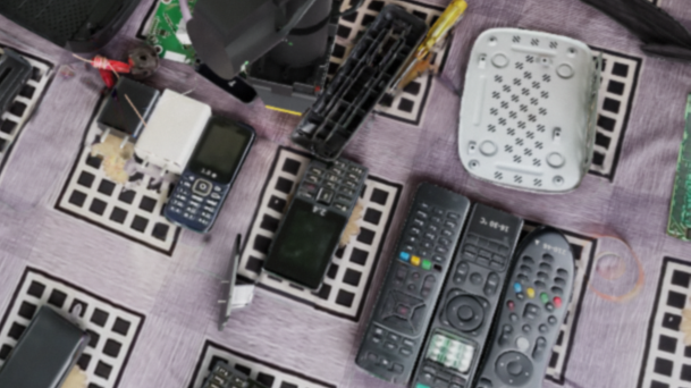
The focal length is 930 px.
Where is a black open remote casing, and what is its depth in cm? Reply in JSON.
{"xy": [315, 129], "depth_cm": 89.9}
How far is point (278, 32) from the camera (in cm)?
71.3
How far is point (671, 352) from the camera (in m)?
0.810
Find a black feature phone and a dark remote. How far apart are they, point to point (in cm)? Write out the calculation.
Black feature phone: at (286, 259), depth ≈ 84.8 cm
Dark remote: at (539, 302), depth ≈ 81.3 cm
Gap in the image plane ≈ 22.3 cm
Depth gap = 84.8 - 81.3 = 3.5 cm
Distance = √(gap in the image plane² + depth gap²) = √(22.3² + 3.5²) = 22.6 cm
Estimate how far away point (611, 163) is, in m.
0.882
